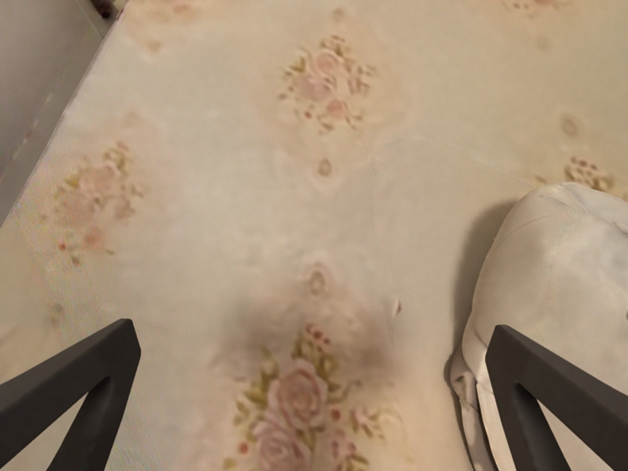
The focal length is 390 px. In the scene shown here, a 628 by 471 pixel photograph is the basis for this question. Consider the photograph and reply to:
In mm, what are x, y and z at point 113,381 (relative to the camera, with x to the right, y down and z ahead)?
(-50, 37, 97)

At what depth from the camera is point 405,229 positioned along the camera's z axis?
1.479 feet

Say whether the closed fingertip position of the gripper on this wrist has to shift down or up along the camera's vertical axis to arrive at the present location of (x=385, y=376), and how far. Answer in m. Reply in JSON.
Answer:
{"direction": "down", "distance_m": 0.110}

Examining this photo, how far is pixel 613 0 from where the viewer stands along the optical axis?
22.96 inches

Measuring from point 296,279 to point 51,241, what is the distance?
334 millimetres

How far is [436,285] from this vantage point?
0.416 m

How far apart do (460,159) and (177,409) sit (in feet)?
1.421

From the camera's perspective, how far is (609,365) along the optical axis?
256mm

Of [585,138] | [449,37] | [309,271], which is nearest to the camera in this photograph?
[309,271]

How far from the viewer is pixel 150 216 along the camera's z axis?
505 mm

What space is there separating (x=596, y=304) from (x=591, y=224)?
5.9 cm

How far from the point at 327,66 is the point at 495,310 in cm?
44.6

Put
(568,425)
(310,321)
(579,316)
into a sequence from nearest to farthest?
(568,425), (579,316), (310,321)

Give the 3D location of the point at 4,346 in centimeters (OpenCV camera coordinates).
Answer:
(-35.8, 12.8, 44.6)

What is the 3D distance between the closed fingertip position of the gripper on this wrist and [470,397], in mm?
290

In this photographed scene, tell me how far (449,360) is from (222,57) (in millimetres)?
562

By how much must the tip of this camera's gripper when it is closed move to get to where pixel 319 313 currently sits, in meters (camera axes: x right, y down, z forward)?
(0.006, 0.056, 0.309)

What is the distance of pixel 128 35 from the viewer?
2.272 feet

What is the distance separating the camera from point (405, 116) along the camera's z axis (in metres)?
0.528

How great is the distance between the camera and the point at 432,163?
48.8 cm

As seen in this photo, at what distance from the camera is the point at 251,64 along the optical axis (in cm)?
61.6

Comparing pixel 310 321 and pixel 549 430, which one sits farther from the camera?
pixel 310 321

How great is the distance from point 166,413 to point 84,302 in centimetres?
17.4

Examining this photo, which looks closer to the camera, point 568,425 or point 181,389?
point 568,425

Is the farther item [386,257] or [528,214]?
[386,257]

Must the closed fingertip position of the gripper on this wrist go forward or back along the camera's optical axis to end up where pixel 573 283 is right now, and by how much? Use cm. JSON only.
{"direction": "forward", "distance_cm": 14.7}

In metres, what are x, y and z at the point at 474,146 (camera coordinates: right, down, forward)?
(0.206, -0.113, 0.492)
